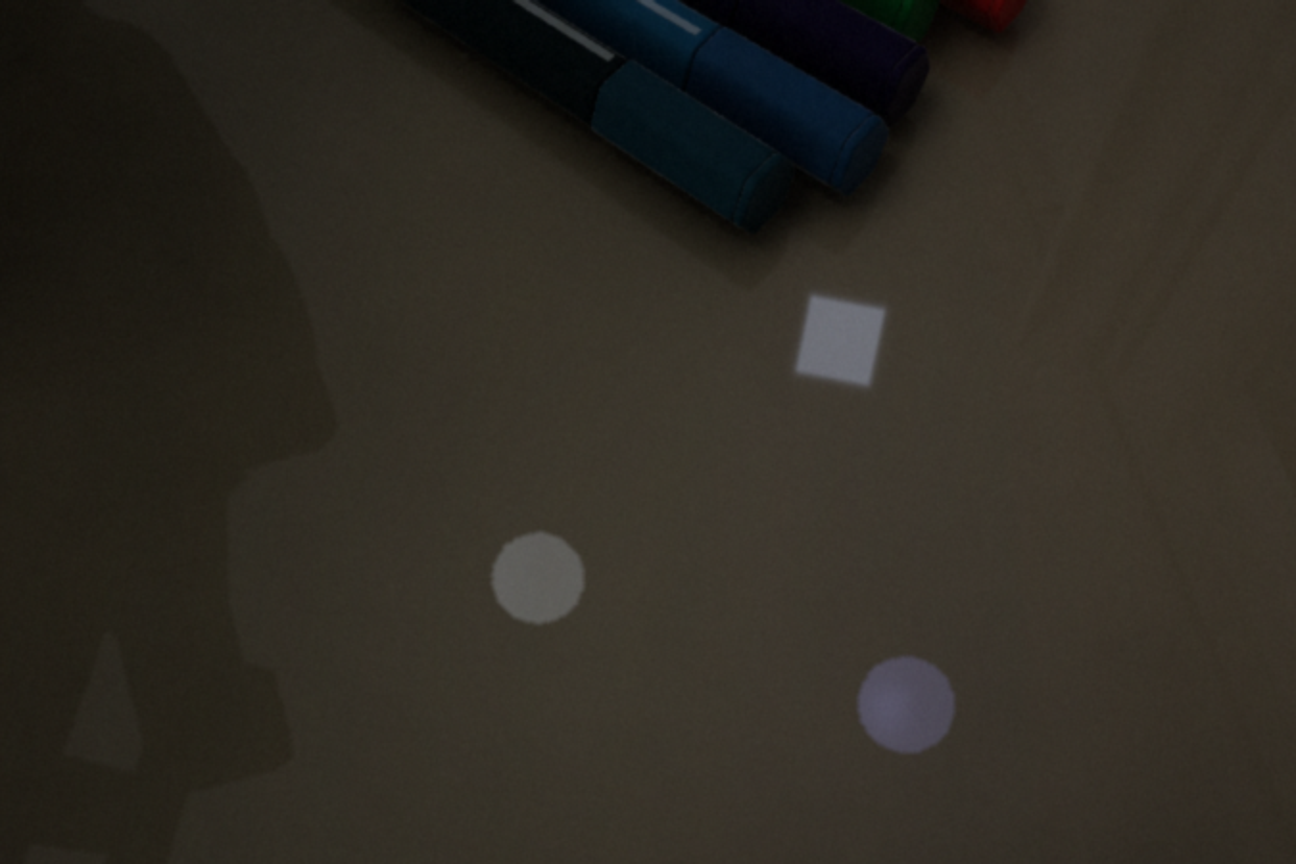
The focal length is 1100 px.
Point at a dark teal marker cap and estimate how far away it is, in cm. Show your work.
Position in the image: (688, 150)
Opposite edges: (601, 84), (781, 205)
Size in pixels = √((781 - 601)² + (205 - 84)²) = 217 px
Real size ≈ 2.8 cm
Depth = focal length · real size / size in pixels = 1100 · 2.8 / 217 = 14.2 cm
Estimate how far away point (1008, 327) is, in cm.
14.2
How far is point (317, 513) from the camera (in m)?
0.131
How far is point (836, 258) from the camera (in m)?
0.146
